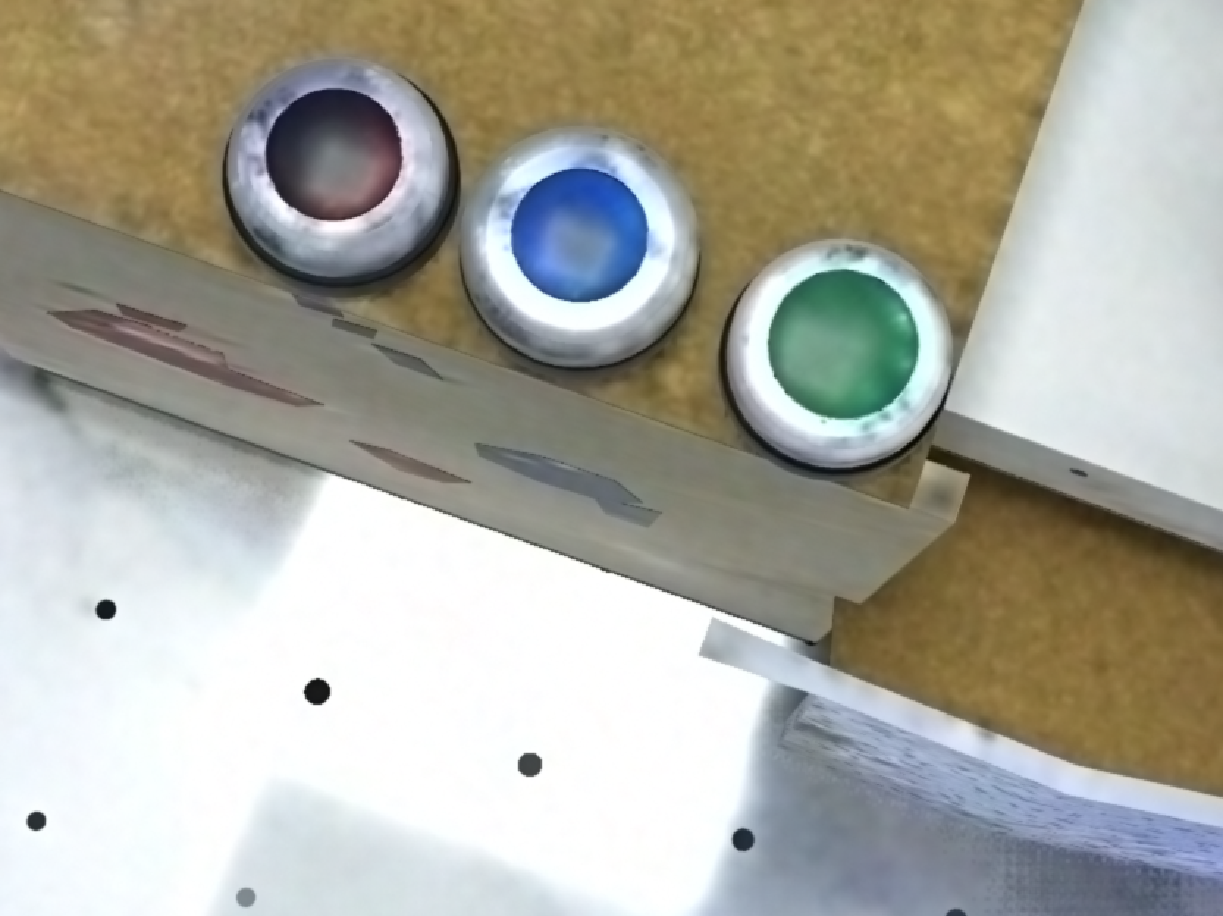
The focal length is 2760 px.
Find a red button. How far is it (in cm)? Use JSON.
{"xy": [380, 242], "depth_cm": 80.2}
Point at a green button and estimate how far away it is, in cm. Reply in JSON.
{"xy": [865, 354], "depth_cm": 79.8}
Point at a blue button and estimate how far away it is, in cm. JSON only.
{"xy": [574, 351], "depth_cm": 79.8}
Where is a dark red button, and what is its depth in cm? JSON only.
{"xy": [336, 147], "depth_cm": 80.2}
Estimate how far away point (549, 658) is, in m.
1.24
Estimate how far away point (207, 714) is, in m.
1.22
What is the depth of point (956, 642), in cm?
106.0
